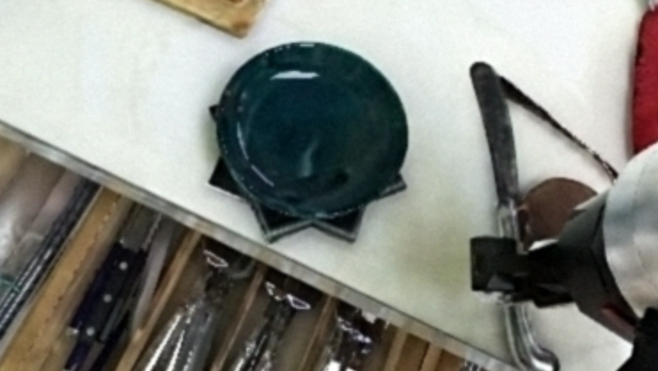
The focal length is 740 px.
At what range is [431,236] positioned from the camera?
0.51 metres

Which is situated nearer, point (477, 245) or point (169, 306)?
point (477, 245)

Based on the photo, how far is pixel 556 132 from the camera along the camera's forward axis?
0.55m

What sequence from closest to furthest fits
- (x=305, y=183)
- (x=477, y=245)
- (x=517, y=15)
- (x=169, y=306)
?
1. (x=477, y=245)
2. (x=305, y=183)
3. (x=517, y=15)
4. (x=169, y=306)

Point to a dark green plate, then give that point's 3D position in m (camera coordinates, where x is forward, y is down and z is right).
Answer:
(334, 155), at (0.505, -0.021, 0.003)

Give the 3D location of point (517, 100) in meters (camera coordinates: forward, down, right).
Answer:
(0.552, -0.064, 0.139)

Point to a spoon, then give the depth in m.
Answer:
[213, 256], 0.662 m

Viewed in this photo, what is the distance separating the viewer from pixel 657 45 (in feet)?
1.89

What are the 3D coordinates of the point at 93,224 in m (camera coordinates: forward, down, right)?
(0.619, 0.032, -0.197)

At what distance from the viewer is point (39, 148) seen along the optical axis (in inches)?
20.09

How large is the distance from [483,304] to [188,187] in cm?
20.9

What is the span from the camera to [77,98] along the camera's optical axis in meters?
0.51

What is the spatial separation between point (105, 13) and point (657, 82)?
0.41 m

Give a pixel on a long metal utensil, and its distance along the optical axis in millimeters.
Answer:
(501, 139), 539 millimeters

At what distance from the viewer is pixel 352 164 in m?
0.50

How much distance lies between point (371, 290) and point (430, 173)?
3.74 inches

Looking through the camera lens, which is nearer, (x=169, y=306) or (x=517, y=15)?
(x=517, y=15)

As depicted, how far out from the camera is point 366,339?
65.5 centimetres

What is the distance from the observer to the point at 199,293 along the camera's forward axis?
25.25 inches

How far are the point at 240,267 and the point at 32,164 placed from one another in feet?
0.67
